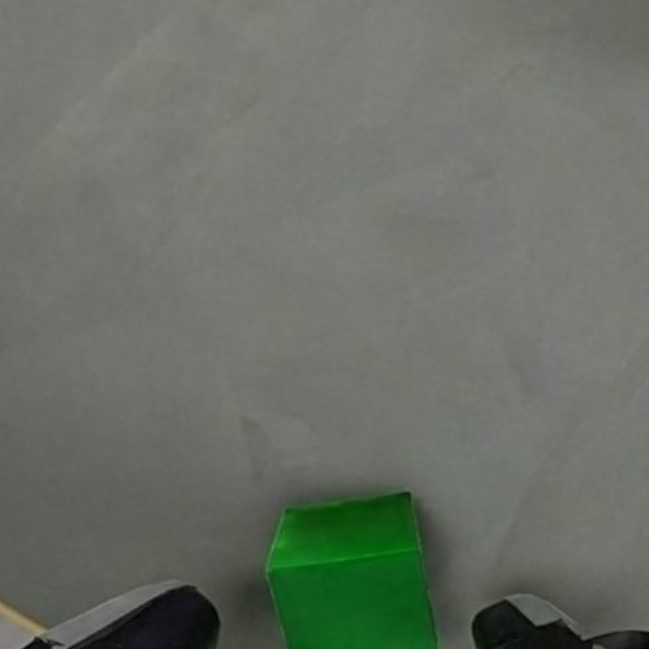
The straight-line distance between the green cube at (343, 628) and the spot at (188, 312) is 0.099 metres.
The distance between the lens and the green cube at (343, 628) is 0.150 metres.
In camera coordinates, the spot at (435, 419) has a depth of 0.180 metres.
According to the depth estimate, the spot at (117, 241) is 0.181 metres from the camera.
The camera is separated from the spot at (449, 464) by 0.182 metres.
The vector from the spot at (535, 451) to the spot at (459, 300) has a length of 0.053 metres.
